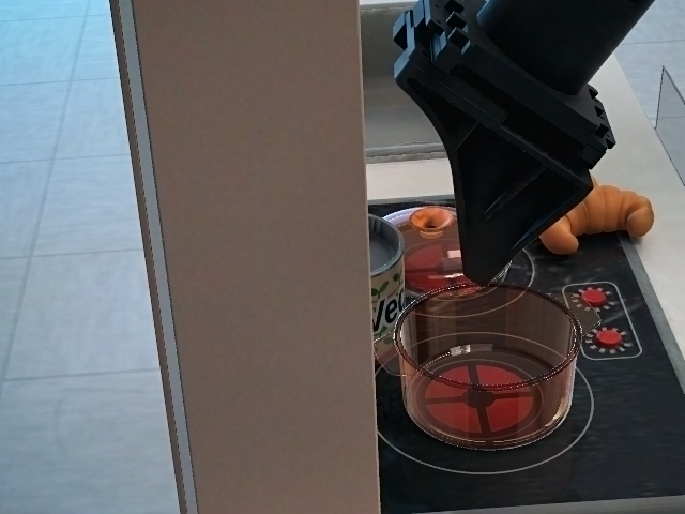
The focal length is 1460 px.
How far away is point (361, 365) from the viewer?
55.5cm

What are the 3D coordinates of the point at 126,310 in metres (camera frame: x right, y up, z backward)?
(-0.296, -0.073, -1.997)

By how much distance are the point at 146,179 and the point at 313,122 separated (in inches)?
2.44

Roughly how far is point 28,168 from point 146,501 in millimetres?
860

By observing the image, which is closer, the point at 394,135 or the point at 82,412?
the point at 394,135

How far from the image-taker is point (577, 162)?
64.4cm

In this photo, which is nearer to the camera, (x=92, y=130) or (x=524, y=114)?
(x=524, y=114)

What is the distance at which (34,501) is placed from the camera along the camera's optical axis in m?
1.672

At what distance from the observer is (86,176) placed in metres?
2.326

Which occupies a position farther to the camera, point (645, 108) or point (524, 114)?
point (645, 108)

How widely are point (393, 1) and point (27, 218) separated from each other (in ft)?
4.019

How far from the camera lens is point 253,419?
0.566 meters

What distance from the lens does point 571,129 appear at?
62.3 cm

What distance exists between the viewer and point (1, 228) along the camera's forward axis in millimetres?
2198

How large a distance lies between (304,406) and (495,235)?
5.98 inches

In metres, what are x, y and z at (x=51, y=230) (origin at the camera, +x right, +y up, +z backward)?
(-0.436, 0.039, -2.186)

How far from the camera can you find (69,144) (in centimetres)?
242.4
